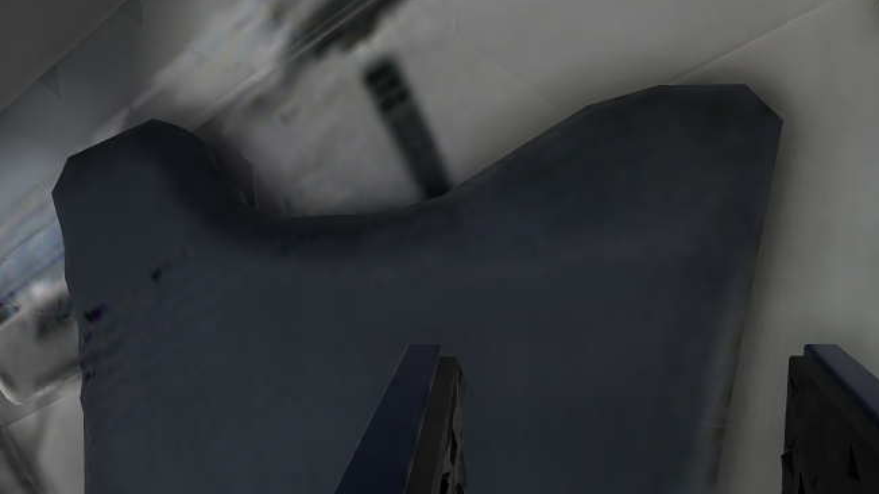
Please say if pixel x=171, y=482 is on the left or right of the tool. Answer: left
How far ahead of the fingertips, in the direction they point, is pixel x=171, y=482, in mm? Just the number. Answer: 59
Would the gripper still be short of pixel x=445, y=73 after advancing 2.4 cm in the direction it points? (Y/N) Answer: Y
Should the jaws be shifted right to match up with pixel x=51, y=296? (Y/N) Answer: N
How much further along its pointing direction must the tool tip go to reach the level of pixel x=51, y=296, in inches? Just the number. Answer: 3.5
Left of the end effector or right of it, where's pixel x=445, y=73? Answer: left
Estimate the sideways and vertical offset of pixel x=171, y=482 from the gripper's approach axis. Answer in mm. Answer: 76 to the left / 34 down
